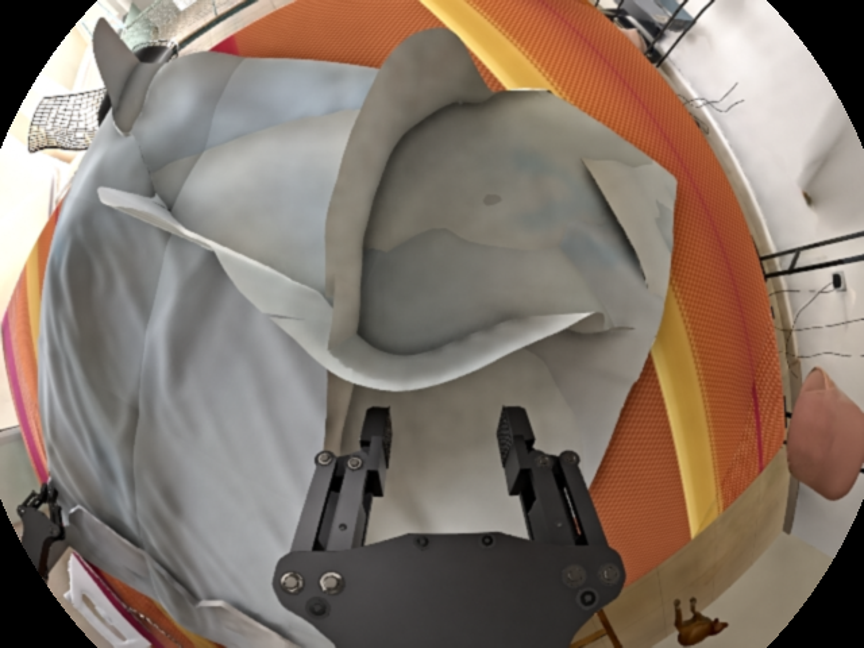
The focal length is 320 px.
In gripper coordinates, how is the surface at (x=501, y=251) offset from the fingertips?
Right: 1.6 inches, up: 1.3 inches, forward: 4.6 inches.
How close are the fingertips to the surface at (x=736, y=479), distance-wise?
16.4 inches.
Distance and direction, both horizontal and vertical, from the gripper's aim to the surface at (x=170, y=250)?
Left: 9.9 inches, up: 1.6 inches.
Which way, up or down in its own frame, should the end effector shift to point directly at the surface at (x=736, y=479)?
Down.
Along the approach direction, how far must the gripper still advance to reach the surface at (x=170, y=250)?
5.7 inches.
